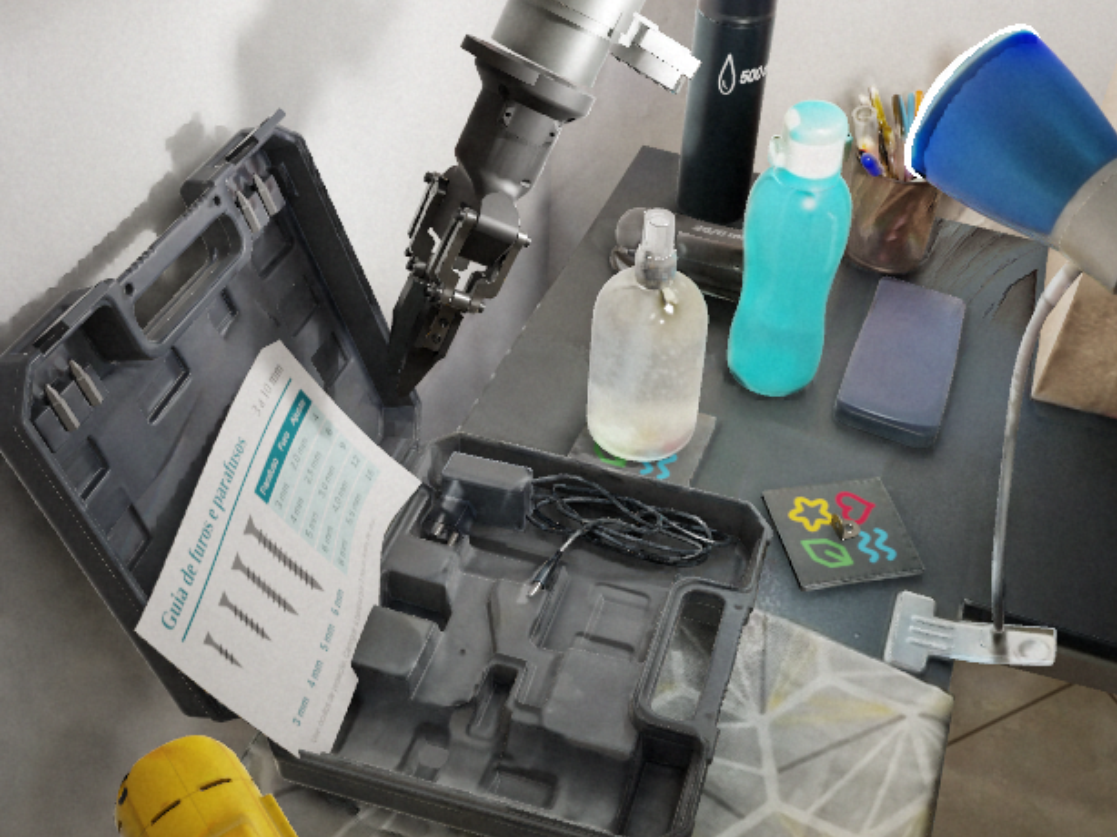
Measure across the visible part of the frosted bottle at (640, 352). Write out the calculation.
Physical span ≈ 7.4 cm
Opposite edges: (591, 347), (703, 360)
Apparent span = sqrt((703 - 591)^2 + (360 - 347)^2) = 113 px
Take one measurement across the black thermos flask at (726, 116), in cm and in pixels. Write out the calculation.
Physical span ≈ 6.3 cm
Opposite edges: (684, 112), (760, 120)
Apparent span = sqrt((760 - 684)^2 + (120 - 112)^2) = 76 px
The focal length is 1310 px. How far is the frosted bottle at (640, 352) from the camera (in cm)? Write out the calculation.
Depth = focal length * physical span / apparent span = 1310 * 7.4 / 113 = 85.8 cm
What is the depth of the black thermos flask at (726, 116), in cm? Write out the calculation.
Depth = focal length * physical span / apparent span = 1310 * 6.3 / 76 = 108.6 cm
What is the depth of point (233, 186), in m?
0.719
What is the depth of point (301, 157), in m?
0.741
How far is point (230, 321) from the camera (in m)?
0.714
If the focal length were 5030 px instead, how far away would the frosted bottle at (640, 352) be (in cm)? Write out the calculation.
Depth = focal length * physical span / apparent span = 5030 * 7.4 / 113 = 329.4 cm
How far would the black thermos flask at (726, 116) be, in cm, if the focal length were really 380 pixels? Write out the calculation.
Depth = focal length * physical span / apparent span = 380 * 6.3 / 76 = 31.5 cm
